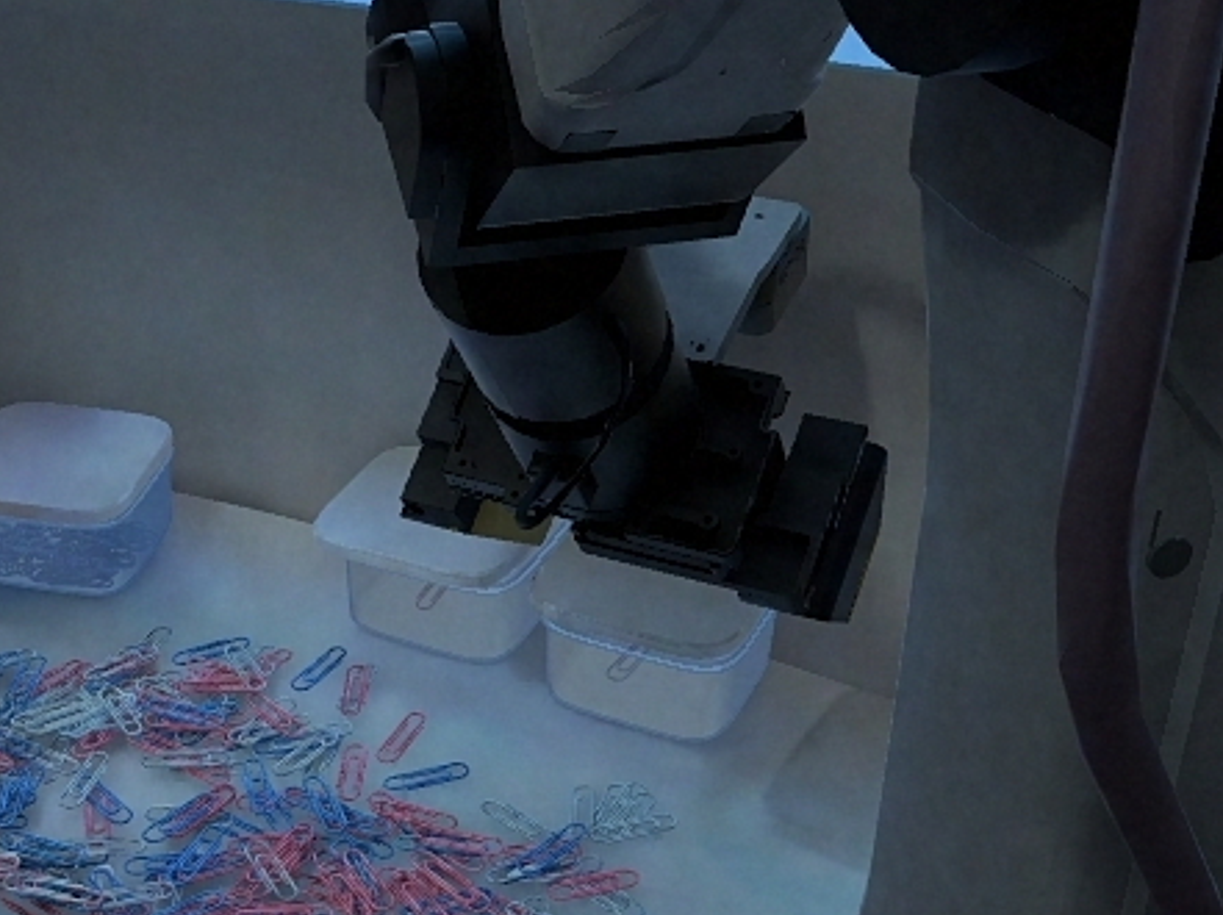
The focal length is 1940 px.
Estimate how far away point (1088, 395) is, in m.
0.177
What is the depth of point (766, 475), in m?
0.566
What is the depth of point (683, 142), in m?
0.413
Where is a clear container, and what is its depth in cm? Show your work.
Position in the image: (691, 694)
Endpoints: (546, 682), (762, 674)
Size in pixels = √((762 − 546)² + (682 − 674)²) = 216 px
Physical size ≈ 7.9 cm
Distance from the camera = focal length × physical size / size in pixels = 1940 × 7.9 / 216 = 71.0 cm
